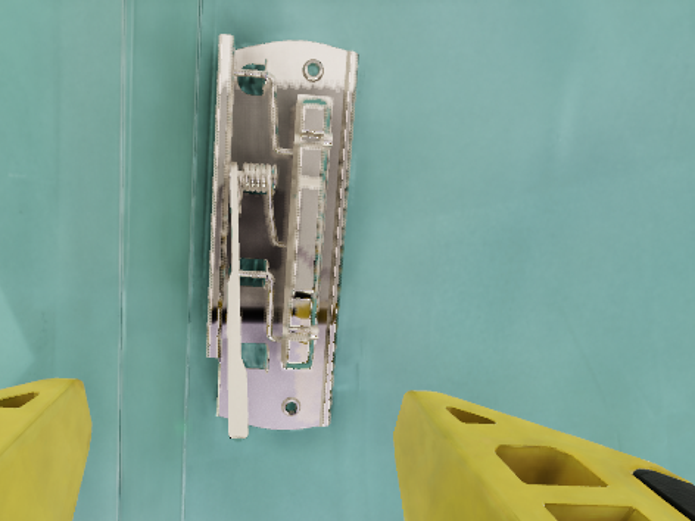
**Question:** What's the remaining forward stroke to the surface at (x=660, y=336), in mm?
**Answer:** 48mm

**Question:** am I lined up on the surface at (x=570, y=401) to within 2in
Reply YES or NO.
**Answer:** NO

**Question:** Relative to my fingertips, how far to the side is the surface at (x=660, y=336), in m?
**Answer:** 0.114m right

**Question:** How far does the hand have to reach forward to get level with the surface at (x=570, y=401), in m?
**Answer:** 0.039m

